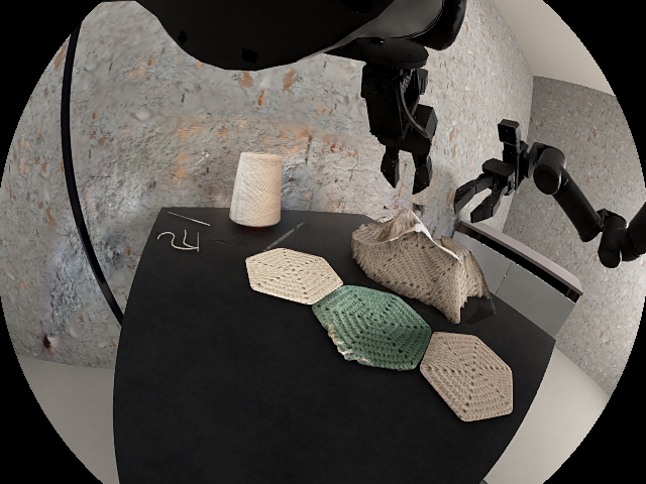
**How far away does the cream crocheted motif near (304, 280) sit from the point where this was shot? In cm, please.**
about 35.1 cm

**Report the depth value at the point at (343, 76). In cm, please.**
about 59.6 cm

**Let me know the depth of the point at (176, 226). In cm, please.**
about 43.2 cm

